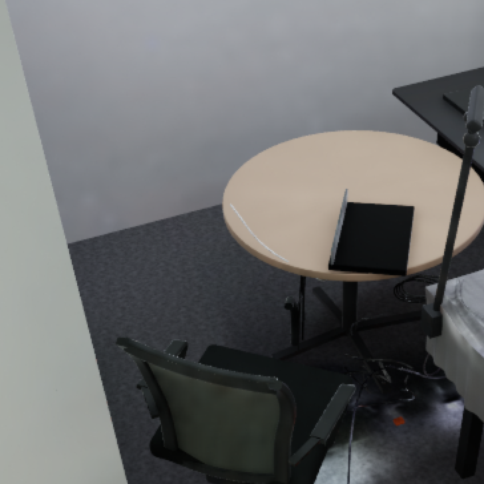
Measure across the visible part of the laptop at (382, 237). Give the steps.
Actual size ~ 23.9 cm
Edge pixels: (336, 229), (410, 243)
Size in the image = sqrt((410 - 336)**2 + (243 - 229)**2) = 75 px
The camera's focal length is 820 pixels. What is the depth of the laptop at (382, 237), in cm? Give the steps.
Depth = focal length * actual size / size in the image = 820 * 23.9 / 75 = 261.3 cm
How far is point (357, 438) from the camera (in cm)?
294.4
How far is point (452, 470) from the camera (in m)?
2.800
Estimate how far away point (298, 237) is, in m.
2.724
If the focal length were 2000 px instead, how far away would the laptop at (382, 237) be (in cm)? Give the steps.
Depth = focal length * actual size / size in the image = 2000 * 23.9 / 75 = 637.3 cm
